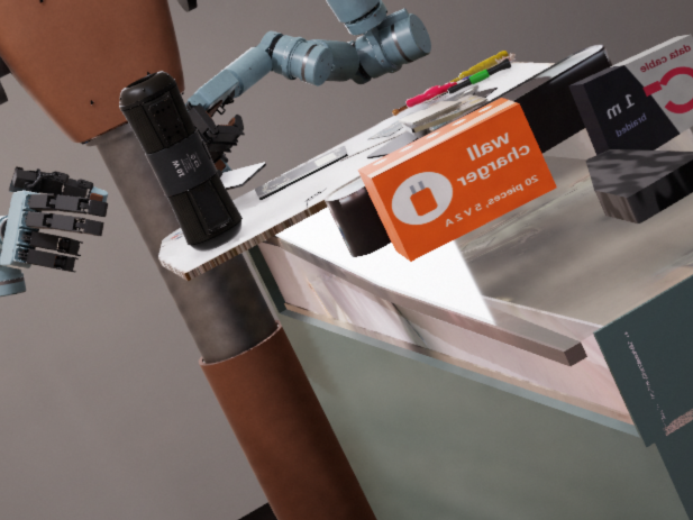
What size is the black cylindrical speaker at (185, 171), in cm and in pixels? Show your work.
Real size ≈ 23.7 cm
Opposite edges: (148, 96), (221, 245)
Apparent size = √((221 - 148)² + (245 - 96)²) = 166 px
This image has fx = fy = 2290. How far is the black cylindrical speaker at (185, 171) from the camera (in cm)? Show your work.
Depth = focal length × real size / apparent size = 2290 × 23.7 / 166 = 326.9 cm
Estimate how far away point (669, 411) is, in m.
2.234
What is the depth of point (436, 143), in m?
2.736
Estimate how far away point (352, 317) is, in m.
3.083
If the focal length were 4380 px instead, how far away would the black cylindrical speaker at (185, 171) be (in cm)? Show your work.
Depth = focal length × real size / apparent size = 4380 × 23.7 / 166 = 625.3 cm
